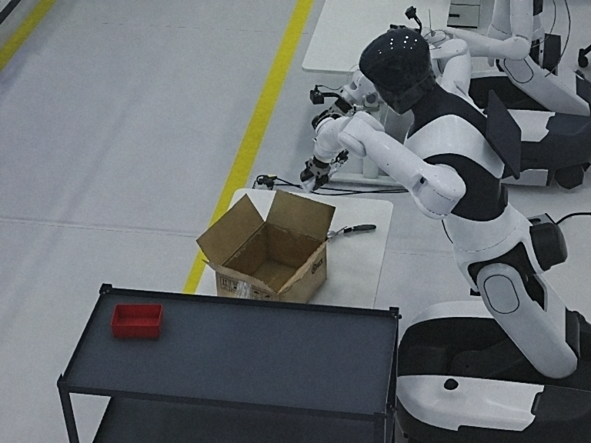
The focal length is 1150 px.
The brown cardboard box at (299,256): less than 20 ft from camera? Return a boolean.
true

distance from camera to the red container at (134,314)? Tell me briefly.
Looks like 10.0 ft.

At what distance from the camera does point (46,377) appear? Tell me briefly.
It's 14.5 ft away.

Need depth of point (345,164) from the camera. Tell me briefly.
I'd say 18.2 ft.

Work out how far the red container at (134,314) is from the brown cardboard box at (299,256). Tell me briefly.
Estimated: 3.0 ft.

